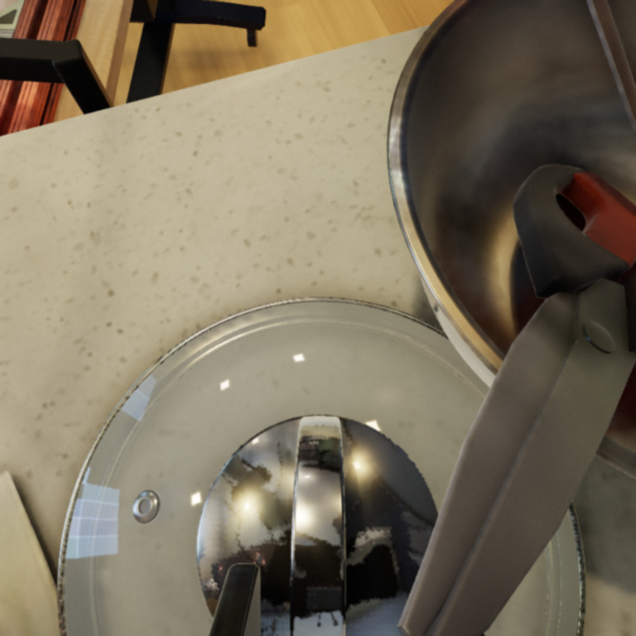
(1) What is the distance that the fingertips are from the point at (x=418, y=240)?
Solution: Approximately 94mm
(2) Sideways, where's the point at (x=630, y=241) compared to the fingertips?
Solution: Right: 111mm
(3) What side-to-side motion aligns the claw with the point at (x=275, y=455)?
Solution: Left: 19mm
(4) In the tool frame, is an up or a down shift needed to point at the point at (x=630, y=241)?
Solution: Up
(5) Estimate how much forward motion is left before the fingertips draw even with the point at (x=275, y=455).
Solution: Approximately 31mm
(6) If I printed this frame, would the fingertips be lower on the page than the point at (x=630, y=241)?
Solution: Yes
